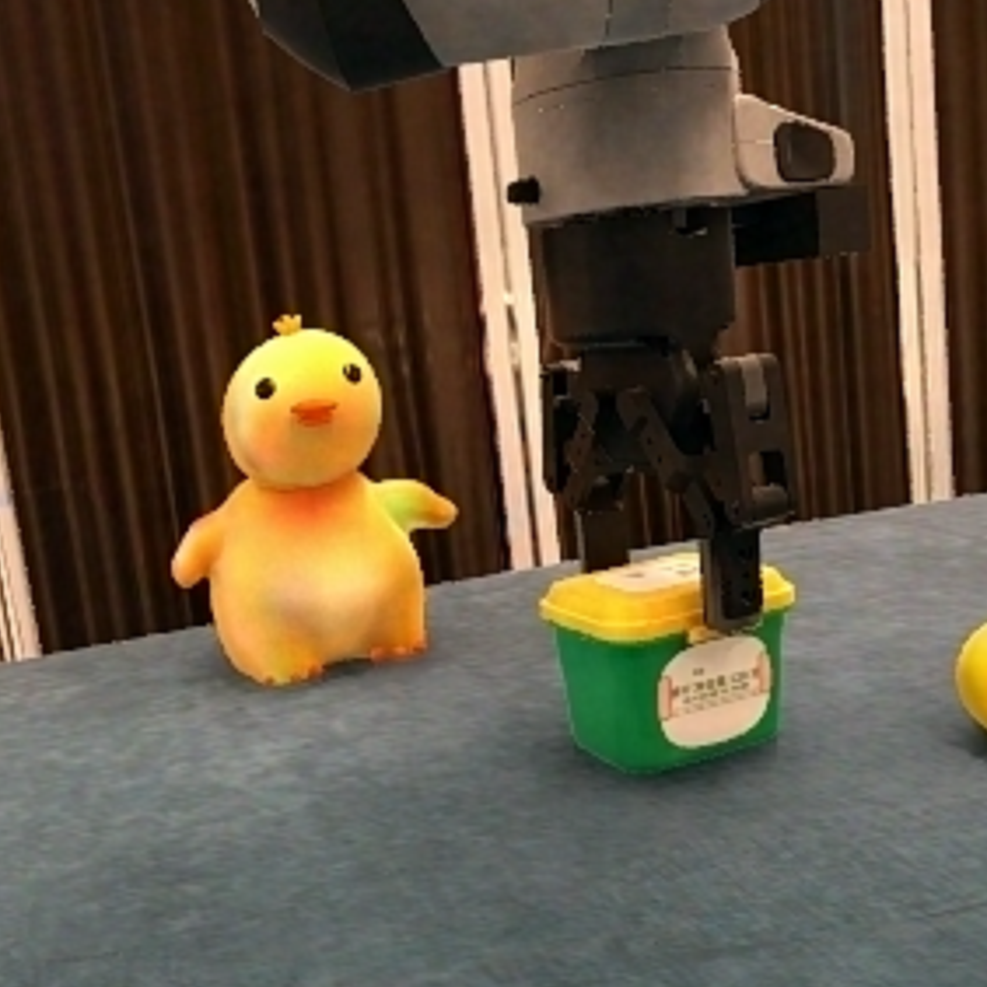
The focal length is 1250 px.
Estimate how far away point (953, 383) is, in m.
1.317
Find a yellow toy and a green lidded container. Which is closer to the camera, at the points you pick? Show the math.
Yellow toy: pixel (285, 544), depth ≈ 69.9 cm
Green lidded container: pixel (729, 677), depth ≈ 50.6 cm
Depths: 50.6 < 69.9
Answer: green lidded container
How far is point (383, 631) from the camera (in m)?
0.721
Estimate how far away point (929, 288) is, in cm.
129.7
